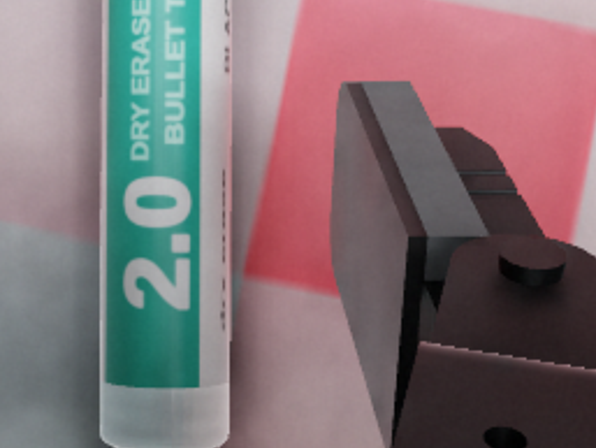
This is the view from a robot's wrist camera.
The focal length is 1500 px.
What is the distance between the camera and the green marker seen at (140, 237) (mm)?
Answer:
182
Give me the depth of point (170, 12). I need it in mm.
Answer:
181
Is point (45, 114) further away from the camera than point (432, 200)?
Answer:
Yes.
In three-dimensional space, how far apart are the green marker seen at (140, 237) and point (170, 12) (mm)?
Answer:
28
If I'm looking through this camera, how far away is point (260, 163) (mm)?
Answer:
199
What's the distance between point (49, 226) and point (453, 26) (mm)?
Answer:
59
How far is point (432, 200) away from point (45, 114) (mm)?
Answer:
80
